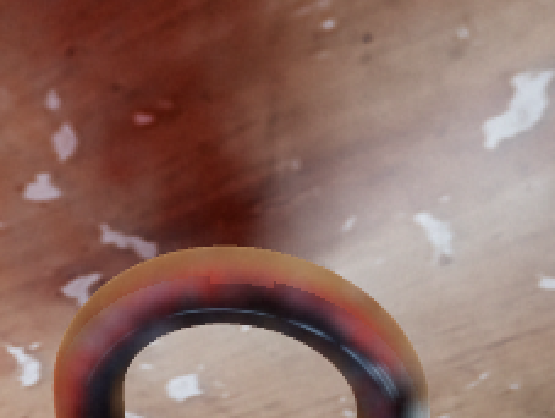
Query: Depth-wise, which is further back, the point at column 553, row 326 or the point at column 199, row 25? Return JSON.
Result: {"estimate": "point at column 553, row 326"}
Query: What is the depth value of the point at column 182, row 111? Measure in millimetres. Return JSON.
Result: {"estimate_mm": 112}
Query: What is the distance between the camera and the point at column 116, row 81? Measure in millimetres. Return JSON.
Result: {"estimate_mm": 110}
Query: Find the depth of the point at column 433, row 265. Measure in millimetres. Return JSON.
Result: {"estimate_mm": 124}
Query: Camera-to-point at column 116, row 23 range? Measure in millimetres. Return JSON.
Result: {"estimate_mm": 106}
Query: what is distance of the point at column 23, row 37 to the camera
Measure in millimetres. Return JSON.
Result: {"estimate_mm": 107}
